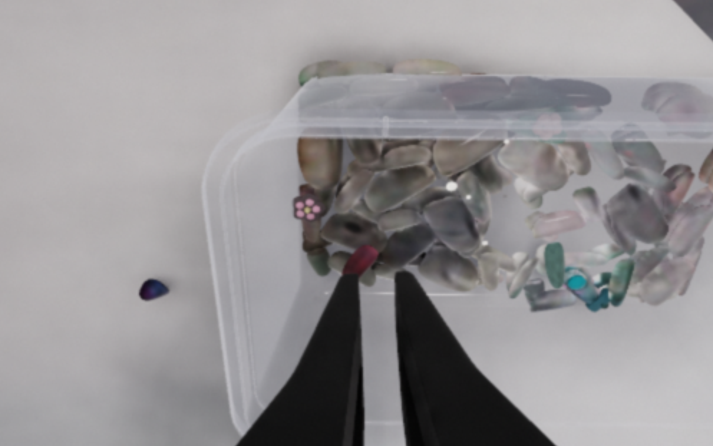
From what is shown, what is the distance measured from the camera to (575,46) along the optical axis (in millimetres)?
152

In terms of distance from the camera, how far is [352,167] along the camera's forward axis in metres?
0.166

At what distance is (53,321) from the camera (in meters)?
0.215

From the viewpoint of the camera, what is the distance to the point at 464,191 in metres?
0.166

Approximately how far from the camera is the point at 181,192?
7.07 inches

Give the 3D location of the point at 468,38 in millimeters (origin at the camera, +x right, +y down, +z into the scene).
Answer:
(31, -52, 150)

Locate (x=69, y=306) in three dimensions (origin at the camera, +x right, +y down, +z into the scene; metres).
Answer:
(-0.107, 0.029, 0.210)

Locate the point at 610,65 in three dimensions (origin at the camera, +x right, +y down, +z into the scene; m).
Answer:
(0.072, -0.046, 0.156)

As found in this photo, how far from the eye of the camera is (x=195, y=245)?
193mm

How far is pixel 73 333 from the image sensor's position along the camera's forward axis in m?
0.219

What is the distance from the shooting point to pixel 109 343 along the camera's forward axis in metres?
0.223

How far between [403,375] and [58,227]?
14.1 centimetres

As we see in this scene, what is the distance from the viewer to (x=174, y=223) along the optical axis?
18.7 centimetres
